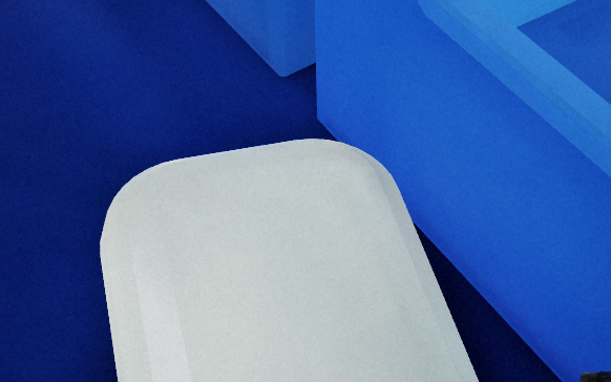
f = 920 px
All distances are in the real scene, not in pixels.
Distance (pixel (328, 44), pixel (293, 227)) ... 3.5 cm
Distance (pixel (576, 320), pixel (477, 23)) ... 3.9 cm
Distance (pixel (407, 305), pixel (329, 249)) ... 1.2 cm
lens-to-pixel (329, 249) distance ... 11.1 cm
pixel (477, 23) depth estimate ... 10.0 cm
